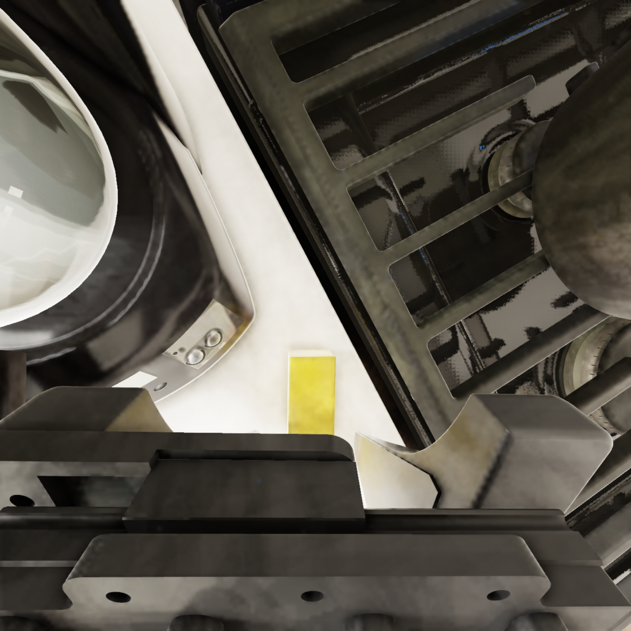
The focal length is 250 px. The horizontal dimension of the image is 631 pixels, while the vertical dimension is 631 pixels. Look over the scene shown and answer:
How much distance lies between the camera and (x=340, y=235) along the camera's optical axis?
0.469ft

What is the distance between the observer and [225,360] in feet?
0.552

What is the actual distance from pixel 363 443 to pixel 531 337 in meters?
0.208

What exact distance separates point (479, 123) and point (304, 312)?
229 millimetres

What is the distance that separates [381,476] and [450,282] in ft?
0.586

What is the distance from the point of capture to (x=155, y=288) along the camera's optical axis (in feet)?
0.387

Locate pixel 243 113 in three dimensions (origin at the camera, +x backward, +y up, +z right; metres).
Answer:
(-0.182, 0.146, -0.052)

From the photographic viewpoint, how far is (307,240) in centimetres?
21.3

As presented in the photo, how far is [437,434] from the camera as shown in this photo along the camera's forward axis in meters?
0.159

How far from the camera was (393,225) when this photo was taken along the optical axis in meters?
0.183

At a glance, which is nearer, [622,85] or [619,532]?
[622,85]

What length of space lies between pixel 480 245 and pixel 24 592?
28.1 centimetres

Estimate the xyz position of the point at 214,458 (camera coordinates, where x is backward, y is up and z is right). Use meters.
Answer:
(-0.037, -0.021, -0.015)

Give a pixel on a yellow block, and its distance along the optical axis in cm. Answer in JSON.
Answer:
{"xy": [302, 403], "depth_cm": 14.8}

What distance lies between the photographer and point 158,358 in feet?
0.404

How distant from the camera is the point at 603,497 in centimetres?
24.8

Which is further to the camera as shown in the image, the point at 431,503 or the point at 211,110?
the point at 211,110

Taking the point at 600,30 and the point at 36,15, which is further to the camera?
the point at 600,30
